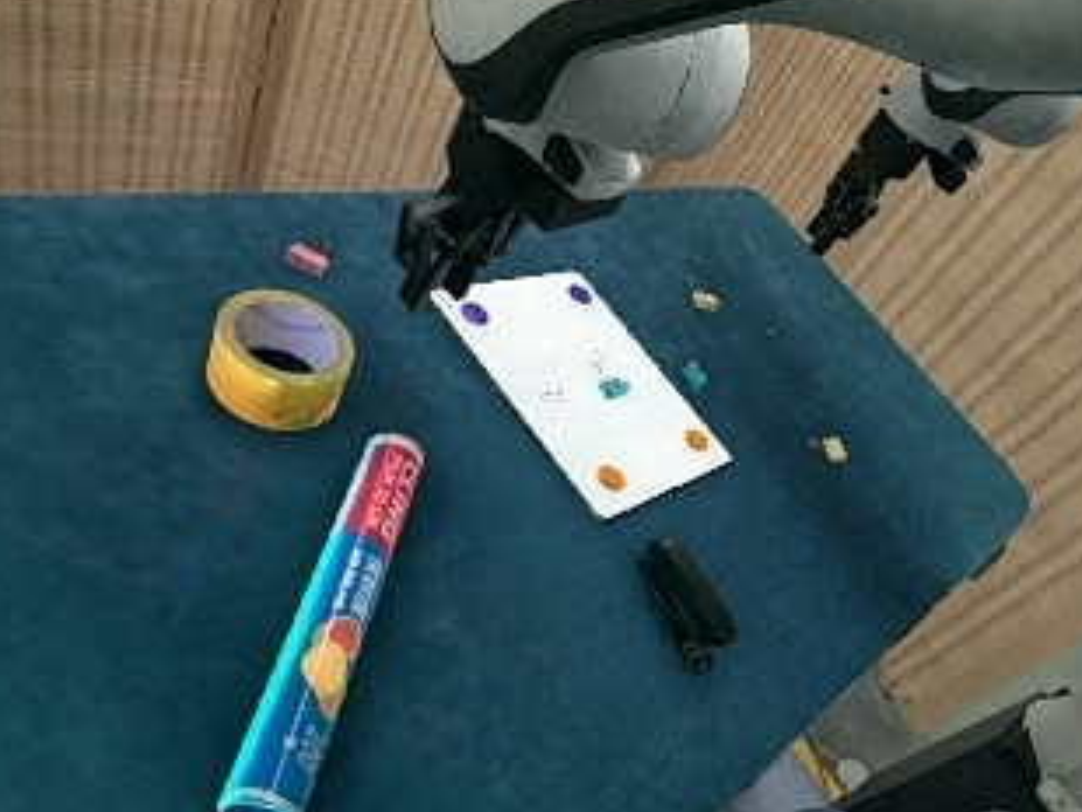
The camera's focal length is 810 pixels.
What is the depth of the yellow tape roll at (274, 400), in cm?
66.7
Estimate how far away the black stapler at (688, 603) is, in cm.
71.9
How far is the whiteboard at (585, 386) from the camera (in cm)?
89.7
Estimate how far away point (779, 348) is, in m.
1.12
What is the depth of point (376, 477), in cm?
60.5
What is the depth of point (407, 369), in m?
0.75
